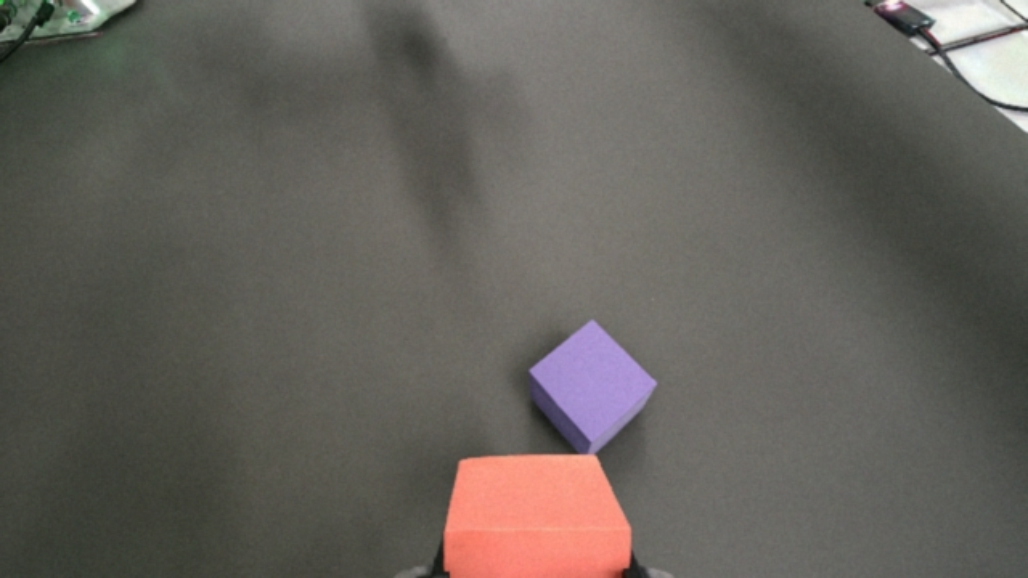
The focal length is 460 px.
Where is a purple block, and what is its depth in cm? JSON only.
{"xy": [604, 397], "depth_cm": 30.3}
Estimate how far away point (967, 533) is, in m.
0.303
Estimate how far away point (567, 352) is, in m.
0.320
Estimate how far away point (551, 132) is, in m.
0.512
